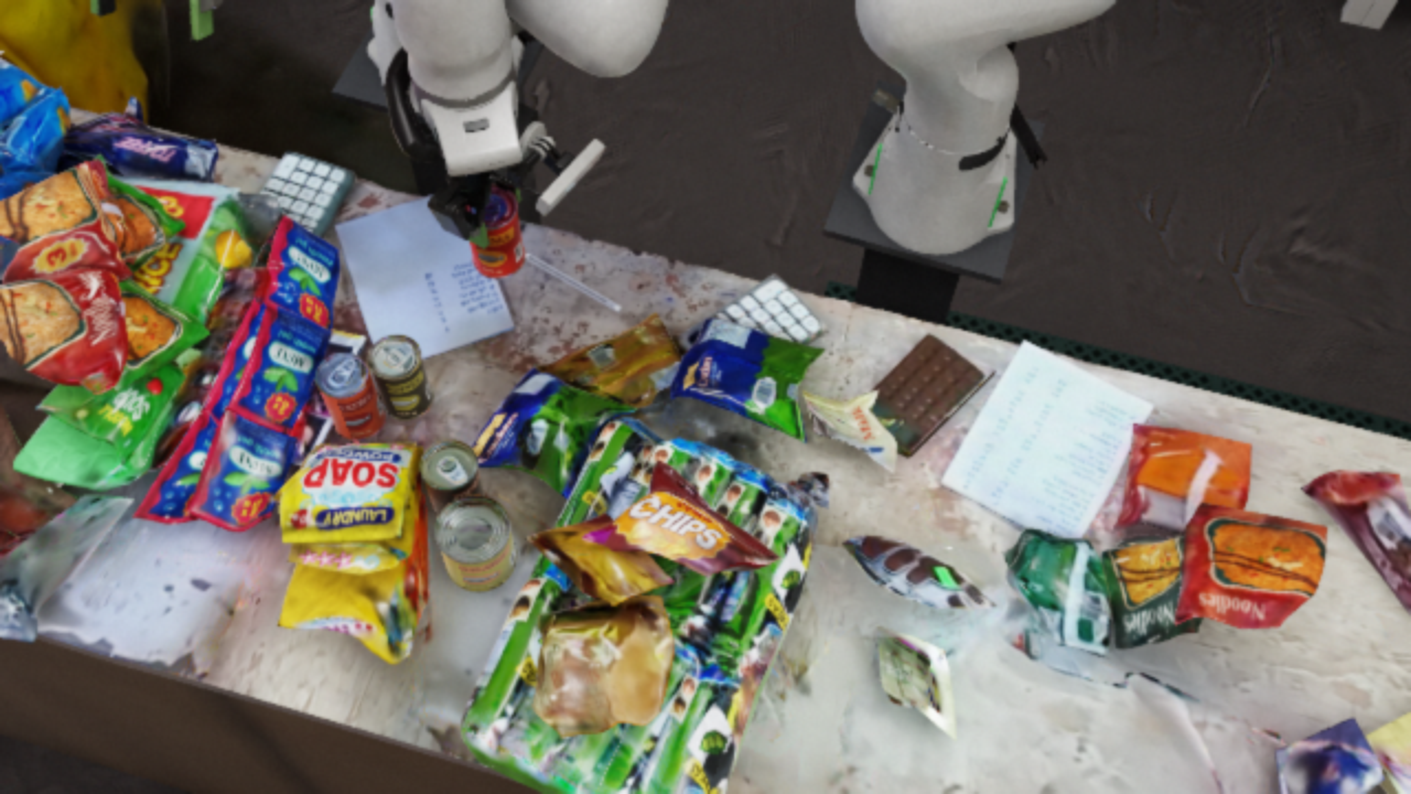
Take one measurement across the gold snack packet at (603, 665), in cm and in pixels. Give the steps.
Actual size ≈ 11.8 cm
Edge pixels: (535, 675), (671, 656)
Size in the image = √((671 - 535)² + (675 - 656)²) = 137 px
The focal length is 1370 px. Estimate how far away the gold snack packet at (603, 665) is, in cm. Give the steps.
Distance from the camera = focal length × actual size / size in the image = 1370 × 11.8 / 137 = 118.0 cm
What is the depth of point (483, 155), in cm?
114.0
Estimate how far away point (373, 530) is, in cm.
127.0
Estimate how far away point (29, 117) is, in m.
1.469
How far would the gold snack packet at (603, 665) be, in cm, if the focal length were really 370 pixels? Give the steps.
Distance from the camera = focal length × actual size / size in the image = 370 × 11.8 / 137 = 31.9 cm
